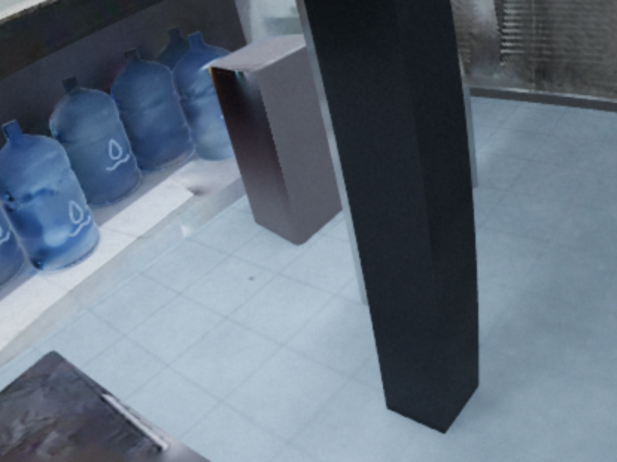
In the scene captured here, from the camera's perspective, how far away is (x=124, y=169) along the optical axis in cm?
204.7

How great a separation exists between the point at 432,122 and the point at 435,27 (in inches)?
4.98

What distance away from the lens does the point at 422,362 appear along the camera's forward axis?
966 millimetres

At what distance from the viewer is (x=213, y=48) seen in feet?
6.666

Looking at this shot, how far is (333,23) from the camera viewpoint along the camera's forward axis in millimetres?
690

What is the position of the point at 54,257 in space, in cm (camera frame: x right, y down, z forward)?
(-80.7, 9.3, 168.3)

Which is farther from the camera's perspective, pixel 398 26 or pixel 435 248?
pixel 435 248

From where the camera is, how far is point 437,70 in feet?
2.354

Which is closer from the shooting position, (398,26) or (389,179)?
(398,26)

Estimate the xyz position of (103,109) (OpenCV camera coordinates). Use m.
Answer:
(-0.742, -0.436, 1.927)

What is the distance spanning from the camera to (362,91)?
2.377 ft

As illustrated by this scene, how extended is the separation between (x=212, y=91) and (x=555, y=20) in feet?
4.693

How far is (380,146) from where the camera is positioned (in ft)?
2.490

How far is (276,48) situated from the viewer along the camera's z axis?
157.5 cm

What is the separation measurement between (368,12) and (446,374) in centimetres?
63.1

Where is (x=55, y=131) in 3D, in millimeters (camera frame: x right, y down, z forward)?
(-922, -354, 1904)

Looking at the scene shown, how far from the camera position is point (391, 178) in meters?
0.779

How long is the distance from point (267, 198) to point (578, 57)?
1071 mm

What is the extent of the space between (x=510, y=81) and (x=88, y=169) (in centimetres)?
156.6

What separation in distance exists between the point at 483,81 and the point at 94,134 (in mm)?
1457
